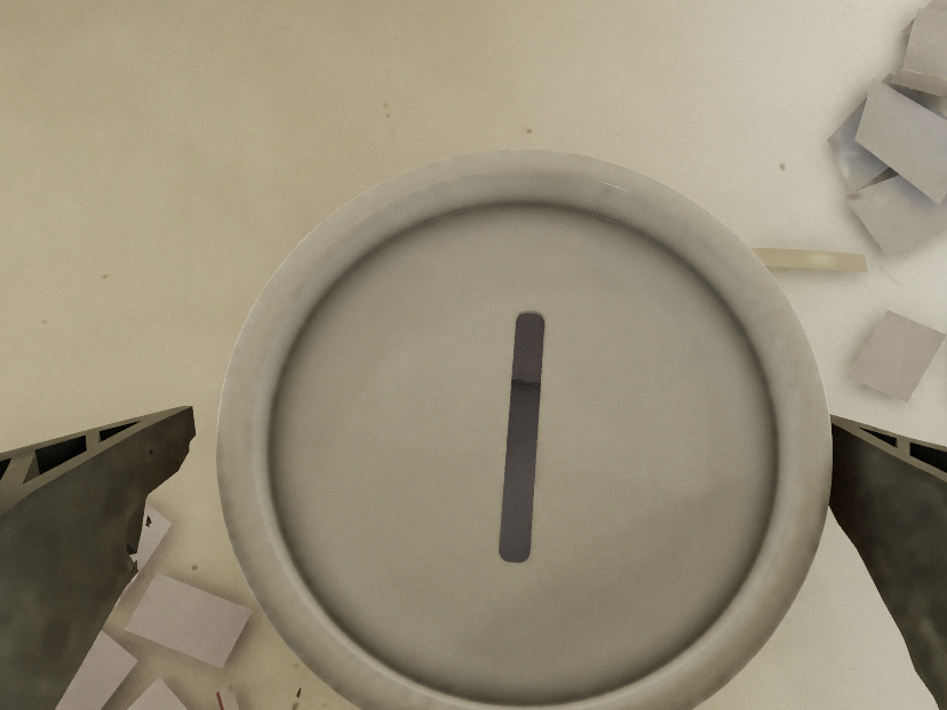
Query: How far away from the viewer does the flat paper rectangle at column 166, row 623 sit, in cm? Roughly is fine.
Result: Roughly 19cm from the viewpoint.
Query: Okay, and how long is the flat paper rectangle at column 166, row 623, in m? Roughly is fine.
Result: 0.02m or so.
